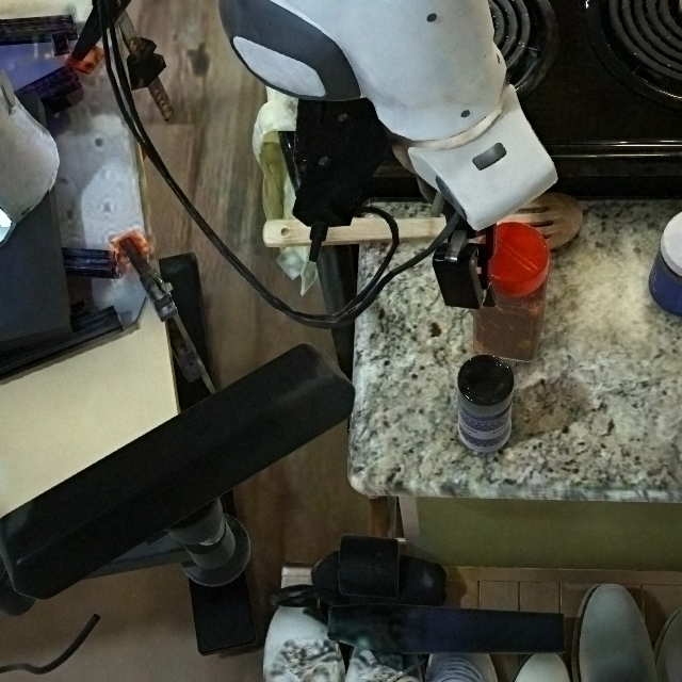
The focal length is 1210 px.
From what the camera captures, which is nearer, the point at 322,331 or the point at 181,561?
the point at 181,561

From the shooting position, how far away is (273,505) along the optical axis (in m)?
1.928

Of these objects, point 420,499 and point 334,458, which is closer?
point 420,499

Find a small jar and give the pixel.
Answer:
(477,429)

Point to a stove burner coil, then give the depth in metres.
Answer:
[676, 70], 1.112 metres

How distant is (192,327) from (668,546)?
0.927 metres

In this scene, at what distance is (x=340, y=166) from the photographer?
825mm

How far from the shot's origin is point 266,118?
4.003 feet

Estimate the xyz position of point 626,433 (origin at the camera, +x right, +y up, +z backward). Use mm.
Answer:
(243, -79, -1034)

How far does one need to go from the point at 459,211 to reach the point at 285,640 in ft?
2.335

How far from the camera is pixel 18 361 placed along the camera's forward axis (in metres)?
1.110

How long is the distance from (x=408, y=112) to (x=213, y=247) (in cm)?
142.4

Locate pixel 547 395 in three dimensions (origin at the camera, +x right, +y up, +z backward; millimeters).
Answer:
(179, -48, -1055)

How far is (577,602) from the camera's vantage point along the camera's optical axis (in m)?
1.377

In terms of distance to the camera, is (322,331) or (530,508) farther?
(322,331)

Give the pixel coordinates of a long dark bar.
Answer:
(518, 636)

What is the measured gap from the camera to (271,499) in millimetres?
1933

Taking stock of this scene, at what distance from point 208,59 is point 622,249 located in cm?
139.8

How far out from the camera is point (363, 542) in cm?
133.6

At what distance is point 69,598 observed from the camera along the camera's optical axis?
1893 millimetres
